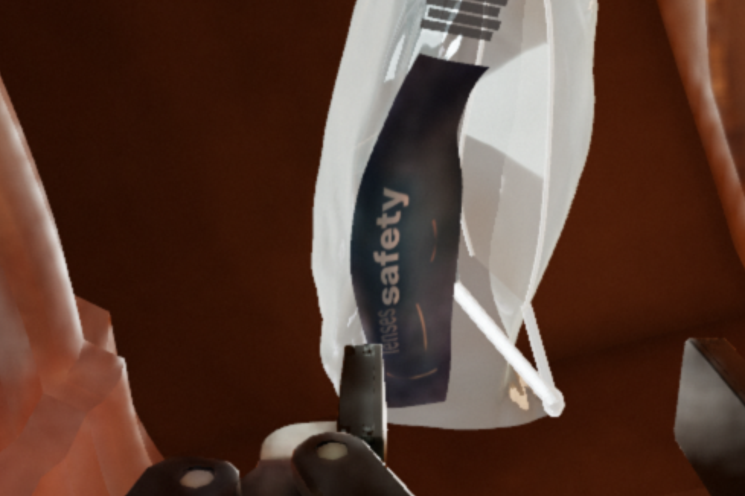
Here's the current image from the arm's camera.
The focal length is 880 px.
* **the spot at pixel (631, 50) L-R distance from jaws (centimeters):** 4 to the right
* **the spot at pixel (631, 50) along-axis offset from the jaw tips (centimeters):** 10
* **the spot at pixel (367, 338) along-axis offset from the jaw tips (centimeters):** 7
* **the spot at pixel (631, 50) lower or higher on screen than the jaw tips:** higher
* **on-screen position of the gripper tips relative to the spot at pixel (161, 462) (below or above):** above
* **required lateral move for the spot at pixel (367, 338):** left
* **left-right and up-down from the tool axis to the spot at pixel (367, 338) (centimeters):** 3 to the left; 2 down
